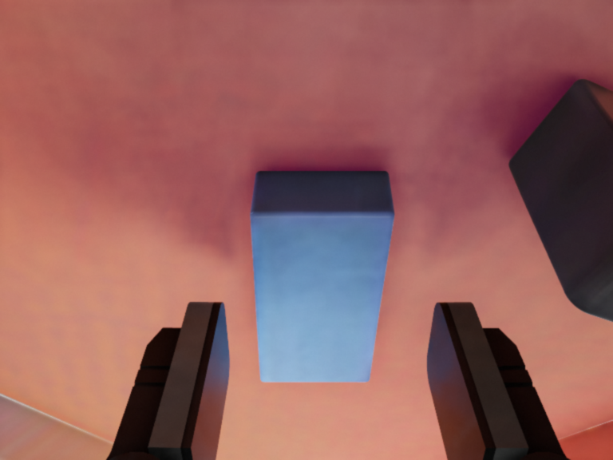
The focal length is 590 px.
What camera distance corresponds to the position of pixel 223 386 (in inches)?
4.83

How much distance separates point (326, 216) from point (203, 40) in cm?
4.1

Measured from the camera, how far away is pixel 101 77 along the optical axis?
116 millimetres

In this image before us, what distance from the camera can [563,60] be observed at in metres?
0.11

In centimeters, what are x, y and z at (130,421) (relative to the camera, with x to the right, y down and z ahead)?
(-3.0, 3.2, 10.0)

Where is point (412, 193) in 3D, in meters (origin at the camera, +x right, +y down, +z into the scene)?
(0.024, -0.008, 0.136)

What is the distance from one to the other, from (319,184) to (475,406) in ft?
0.18

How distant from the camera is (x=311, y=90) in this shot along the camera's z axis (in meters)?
0.12

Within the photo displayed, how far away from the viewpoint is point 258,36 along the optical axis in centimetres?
11.0

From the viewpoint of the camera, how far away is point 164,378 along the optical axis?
10.8 centimetres

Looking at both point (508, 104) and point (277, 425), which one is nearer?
point (508, 104)

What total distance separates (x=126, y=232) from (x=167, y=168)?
0.92 inches

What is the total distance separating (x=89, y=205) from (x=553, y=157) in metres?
0.10

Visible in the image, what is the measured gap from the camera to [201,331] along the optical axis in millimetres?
112

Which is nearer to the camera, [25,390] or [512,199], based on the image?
[512,199]

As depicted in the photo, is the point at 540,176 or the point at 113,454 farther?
the point at 540,176

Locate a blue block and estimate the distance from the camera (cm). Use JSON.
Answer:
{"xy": [328, 283], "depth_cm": 13.3}

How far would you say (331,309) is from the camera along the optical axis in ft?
0.46
